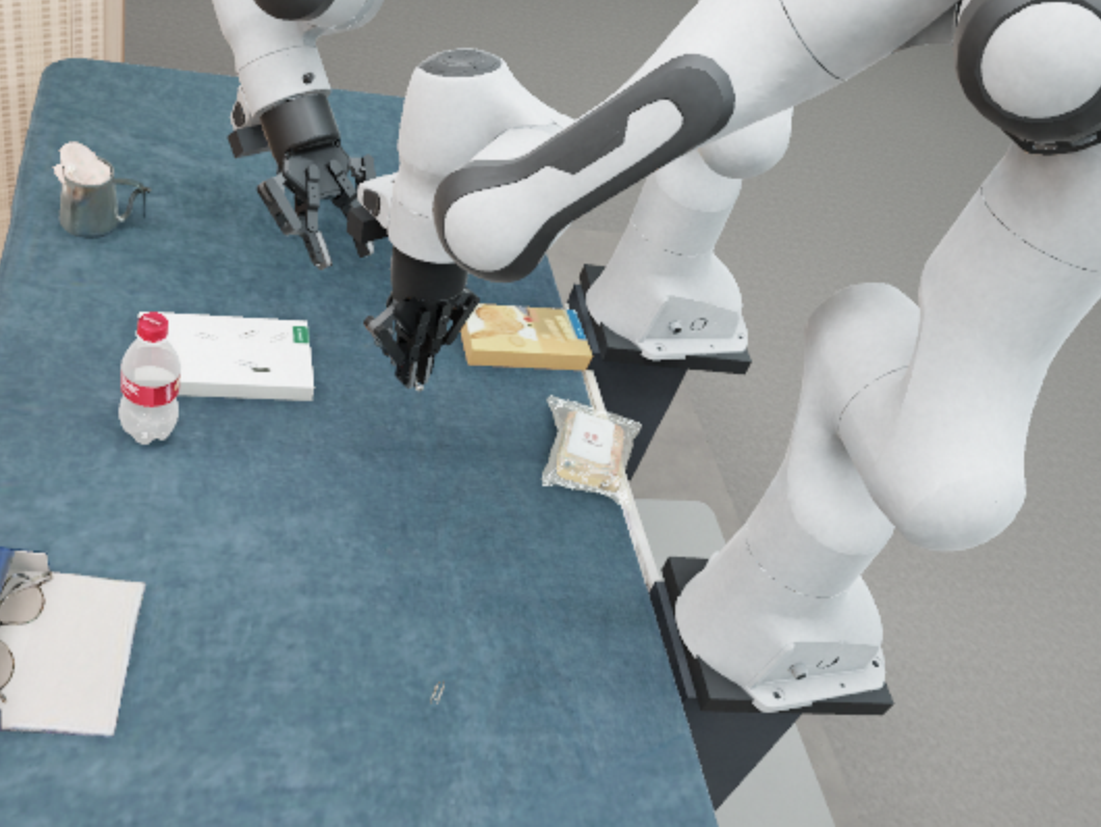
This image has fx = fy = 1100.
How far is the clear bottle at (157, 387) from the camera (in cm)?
108.1
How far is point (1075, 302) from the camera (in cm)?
75.5
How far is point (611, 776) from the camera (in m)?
1.007
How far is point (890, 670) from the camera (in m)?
2.128
